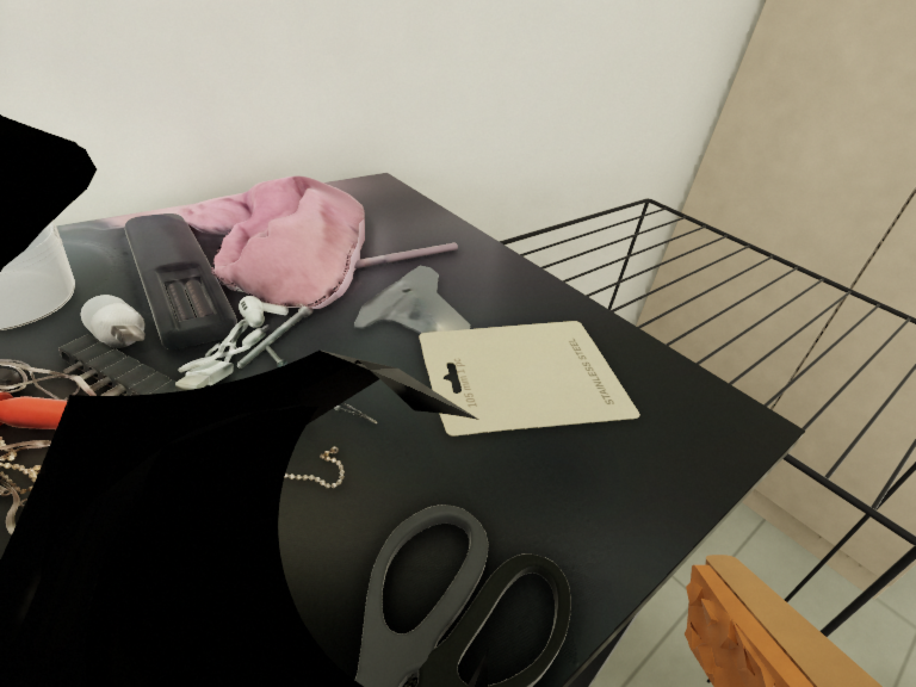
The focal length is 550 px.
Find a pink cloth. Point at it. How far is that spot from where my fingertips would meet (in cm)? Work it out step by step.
Where the fingertips would meet: pixel (425, 602), depth ≈ 7.7 cm
Pink cloth: pixel (315, 245), depth ≈ 38.6 cm
Forward = object depth − fingertip depth = 38.6 − 7.7 = 30.9 cm
Right of the fingertips ≈ -9.6 cm
Down from the fingertips ≈ -10.6 cm
Straight-line distance = √(forward² + right² + down²) = √(30.9² + (-9.6)² + (-10.6)²) = 34.0 cm
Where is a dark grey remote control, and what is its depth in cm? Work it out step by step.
Location: (158, 247)
Edge pixels: (144, 289), (211, 267)
Size in the image = √((211 − 144)² + (289 − 267)²) = 71 px
Physical size ≈ 4.6 cm
Depth = focal length × physical size ÷ size in the image = 550 × 4.6 ÷ 71 = 35.6 cm
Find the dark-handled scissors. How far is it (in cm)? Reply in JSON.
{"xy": [387, 654], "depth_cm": 20.0}
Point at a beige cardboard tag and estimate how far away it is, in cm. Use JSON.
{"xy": [489, 371], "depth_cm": 34.9}
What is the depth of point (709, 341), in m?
1.216
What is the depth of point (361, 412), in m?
0.311
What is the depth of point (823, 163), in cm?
94.8
